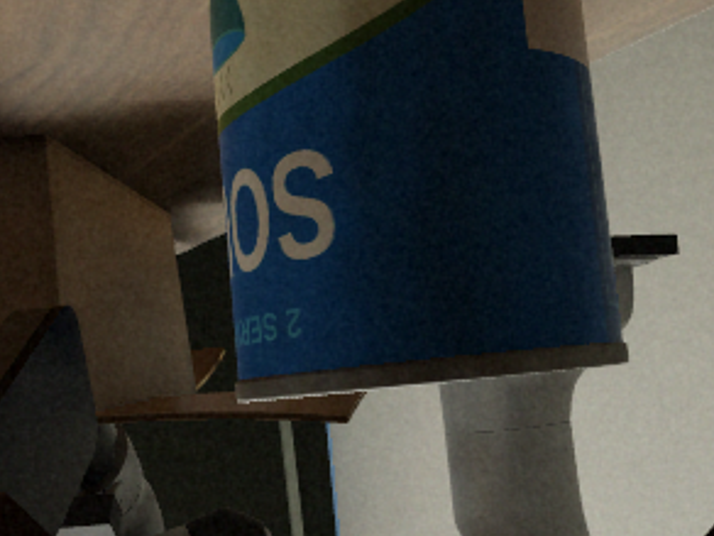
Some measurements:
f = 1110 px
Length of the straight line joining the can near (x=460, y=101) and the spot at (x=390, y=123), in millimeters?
11 mm.
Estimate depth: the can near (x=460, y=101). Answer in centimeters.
16.1 cm.
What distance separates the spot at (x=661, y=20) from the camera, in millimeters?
337 mm.
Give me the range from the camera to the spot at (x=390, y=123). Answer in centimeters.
16.1 cm.
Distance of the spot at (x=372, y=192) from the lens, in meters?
0.160 m.
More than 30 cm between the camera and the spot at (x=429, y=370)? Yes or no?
No.
